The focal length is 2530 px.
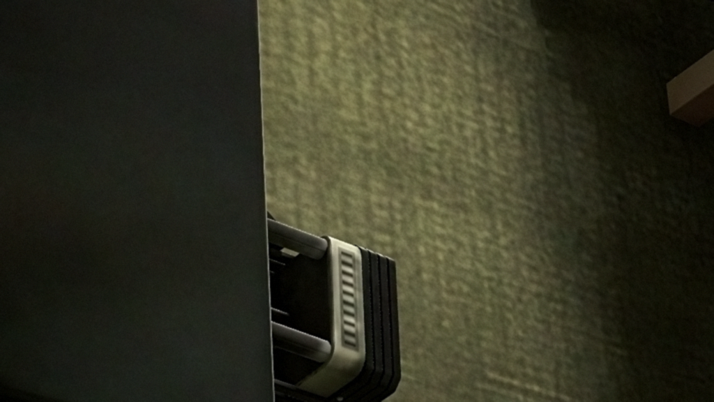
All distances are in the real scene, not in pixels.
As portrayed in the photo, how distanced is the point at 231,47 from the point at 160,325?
0.279 metres

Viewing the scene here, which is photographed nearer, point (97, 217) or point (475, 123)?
point (97, 217)

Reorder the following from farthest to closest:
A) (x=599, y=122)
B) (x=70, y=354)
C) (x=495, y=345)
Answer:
(x=599, y=122), (x=495, y=345), (x=70, y=354)

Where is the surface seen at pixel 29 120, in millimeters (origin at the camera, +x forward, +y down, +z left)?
(1841, -59, 239)

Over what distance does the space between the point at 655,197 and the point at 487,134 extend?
0.251 meters

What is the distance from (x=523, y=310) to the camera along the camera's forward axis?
2.702 metres

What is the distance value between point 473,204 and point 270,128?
0.267 meters

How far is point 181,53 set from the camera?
1.965m

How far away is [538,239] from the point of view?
109.13 inches

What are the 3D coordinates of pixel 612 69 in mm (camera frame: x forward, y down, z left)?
(2999, -156, -304)

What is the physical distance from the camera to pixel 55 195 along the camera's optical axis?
1.822 meters

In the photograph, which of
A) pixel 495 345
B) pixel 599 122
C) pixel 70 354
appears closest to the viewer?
pixel 70 354

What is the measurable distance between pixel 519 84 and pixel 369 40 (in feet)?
0.705

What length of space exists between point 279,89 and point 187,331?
82.4 centimetres

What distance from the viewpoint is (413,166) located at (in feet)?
8.870

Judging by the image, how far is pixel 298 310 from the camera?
233.7 centimetres

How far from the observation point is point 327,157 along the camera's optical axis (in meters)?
2.628

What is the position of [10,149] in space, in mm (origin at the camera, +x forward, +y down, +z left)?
(1817, -37, 249)

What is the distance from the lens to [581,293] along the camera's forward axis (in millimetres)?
2773

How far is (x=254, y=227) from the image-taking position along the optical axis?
192.6 cm

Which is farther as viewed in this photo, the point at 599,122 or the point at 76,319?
the point at 599,122

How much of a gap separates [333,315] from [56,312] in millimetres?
548

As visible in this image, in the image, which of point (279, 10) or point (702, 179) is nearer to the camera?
point (279, 10)
